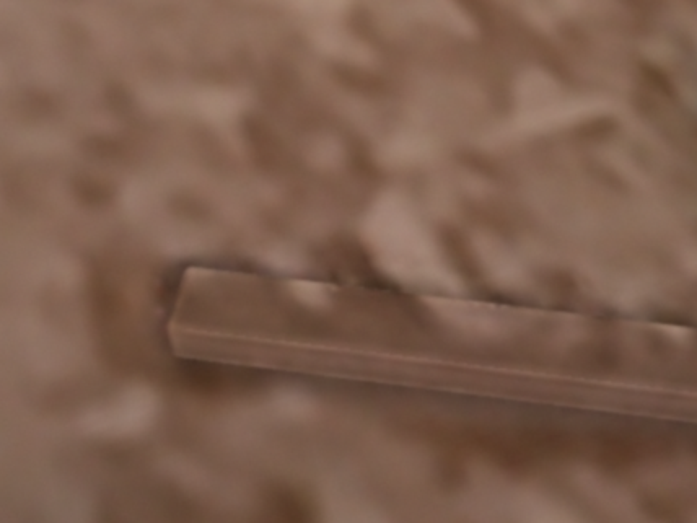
- camera-to-spot at <642, 323> distance: 0.16 meters.
- lens-to-wooden stick at pixel <463, 364> distance: 0.16 meters.
- range to the spot at <585, 380>: 0.16 meters.
- the spot at <225, 277> distance from viewpoint: 0.17 meters.
- the spot at <692, 360> distance from viewpoint: 0.16 meters.
- the spot at <259, 364> camera depth: 0.17 meters.
